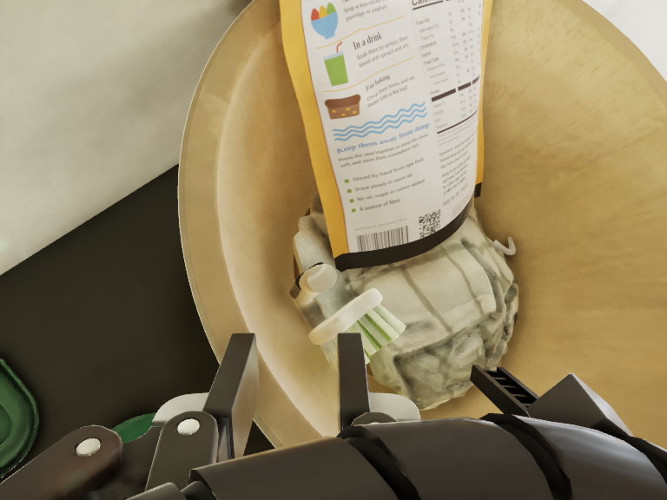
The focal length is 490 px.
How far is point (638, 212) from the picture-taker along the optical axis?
321 millimetres

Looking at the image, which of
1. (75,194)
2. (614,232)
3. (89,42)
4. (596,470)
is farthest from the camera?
(614,232)

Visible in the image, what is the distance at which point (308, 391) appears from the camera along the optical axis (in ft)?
0.800

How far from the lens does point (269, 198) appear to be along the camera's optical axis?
29.9 centimetres

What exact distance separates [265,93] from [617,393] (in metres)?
0.260

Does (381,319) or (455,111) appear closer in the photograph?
(381,319)

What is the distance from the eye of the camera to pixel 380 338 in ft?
0.781

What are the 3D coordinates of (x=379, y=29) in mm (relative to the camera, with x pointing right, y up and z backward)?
(23, 110, -246)

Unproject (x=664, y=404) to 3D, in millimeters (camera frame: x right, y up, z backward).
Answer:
(176, -82, -262)

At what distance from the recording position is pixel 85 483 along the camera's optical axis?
0.308ft

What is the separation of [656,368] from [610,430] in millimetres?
270

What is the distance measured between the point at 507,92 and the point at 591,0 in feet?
1.682

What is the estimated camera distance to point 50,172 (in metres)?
0.242

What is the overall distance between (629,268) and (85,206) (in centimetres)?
34.8

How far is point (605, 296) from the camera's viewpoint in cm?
32.8

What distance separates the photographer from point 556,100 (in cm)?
33.2

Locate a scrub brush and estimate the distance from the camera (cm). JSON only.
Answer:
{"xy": [366, 322], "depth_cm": 24.1}

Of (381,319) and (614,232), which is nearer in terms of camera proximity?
(381,319)
